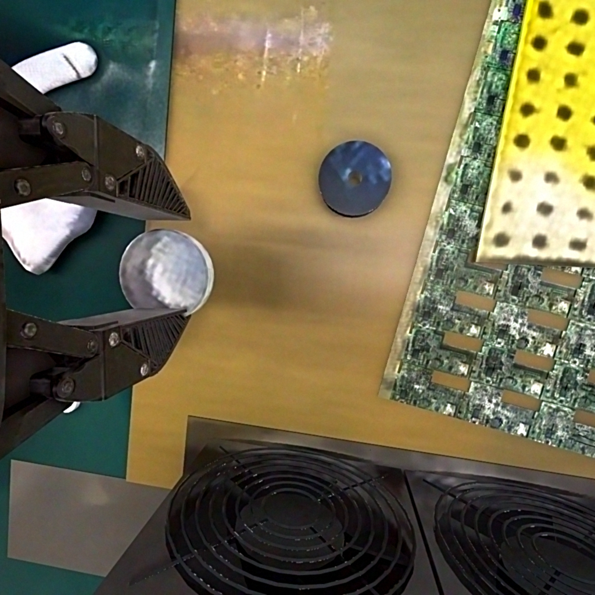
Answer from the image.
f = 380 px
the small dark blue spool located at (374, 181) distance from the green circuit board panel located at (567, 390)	0.164 metres.
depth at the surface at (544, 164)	0.205 metres.
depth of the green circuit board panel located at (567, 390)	0.218 metres.
